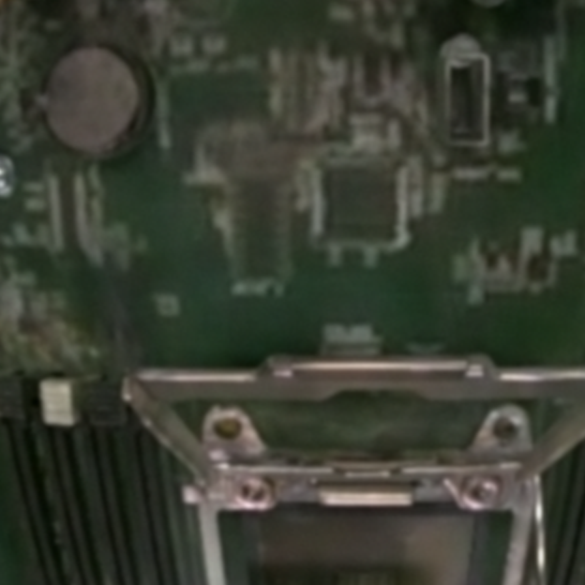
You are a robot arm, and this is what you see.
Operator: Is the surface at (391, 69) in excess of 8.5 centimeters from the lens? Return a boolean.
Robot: true
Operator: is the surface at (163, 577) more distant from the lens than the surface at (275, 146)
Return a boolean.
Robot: true
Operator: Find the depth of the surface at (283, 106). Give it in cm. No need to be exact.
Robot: approximately 12 centimeters
